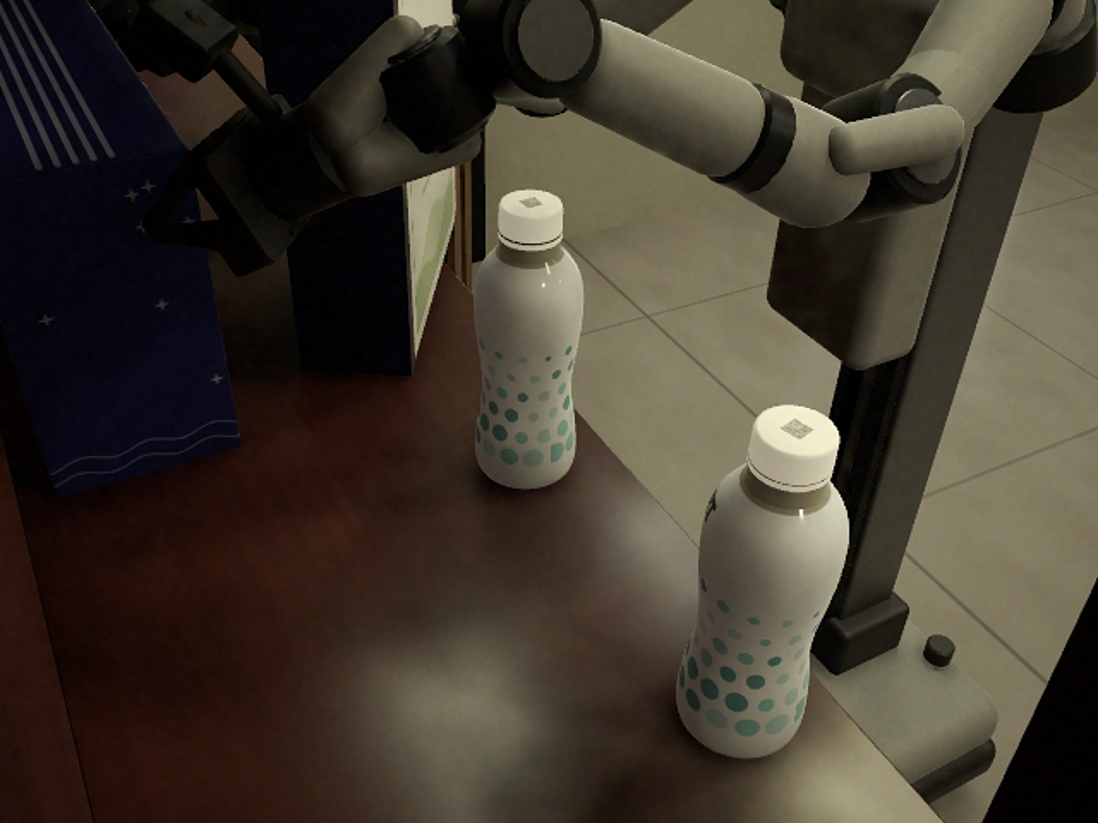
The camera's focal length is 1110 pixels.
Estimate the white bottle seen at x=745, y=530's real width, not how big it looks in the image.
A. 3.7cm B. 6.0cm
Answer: B
